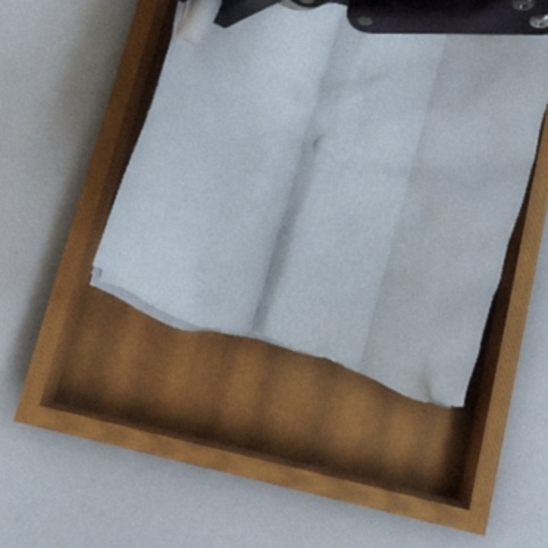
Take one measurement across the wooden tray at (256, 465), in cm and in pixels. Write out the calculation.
True span ~ 17.5 cm
Endpoints: (34, 411), (467, 517)
Span in the image = sqrt((467 - 34)**2 + (517 - 411)**2) = 446 px
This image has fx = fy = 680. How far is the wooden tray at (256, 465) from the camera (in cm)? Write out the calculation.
Distance = focal length * true span / span in the image = 680 * 17.5 / 446 = 26.7 cm
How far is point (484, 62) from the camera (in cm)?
29.5
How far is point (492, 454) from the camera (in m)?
0.269
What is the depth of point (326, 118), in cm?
29.5
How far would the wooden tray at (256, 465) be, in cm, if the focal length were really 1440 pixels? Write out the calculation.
Distance = focal length * true span / span in the image = 1440 * 17.5 / 446 = 56.5 cm
